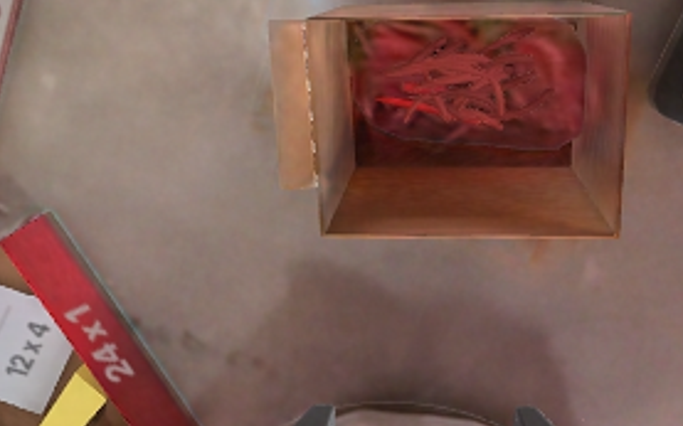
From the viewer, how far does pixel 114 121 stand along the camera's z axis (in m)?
0.90

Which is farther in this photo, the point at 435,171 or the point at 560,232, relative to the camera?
the point at 435,171

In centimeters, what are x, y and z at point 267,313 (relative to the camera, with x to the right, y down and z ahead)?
(-8.5, 11.7, 94.3)

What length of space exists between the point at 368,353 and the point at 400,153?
245 millimetres

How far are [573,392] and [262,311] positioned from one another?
0.38 m

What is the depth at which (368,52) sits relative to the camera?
30.18 inches

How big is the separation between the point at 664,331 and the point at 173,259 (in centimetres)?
56.8

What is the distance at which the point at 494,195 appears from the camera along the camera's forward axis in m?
0.74

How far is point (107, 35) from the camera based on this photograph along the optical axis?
869 millimetres

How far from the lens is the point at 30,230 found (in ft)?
2.91

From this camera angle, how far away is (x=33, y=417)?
101.8 cm

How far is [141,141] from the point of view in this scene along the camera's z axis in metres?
0.90

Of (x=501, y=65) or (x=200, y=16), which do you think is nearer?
(x=501, y=65)

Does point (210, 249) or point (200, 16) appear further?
point (210, 249)

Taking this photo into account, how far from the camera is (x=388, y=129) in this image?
0.79 m

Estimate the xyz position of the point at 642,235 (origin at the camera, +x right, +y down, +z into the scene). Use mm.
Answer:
(333, 25, 859)

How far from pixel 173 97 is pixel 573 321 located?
1.682ft
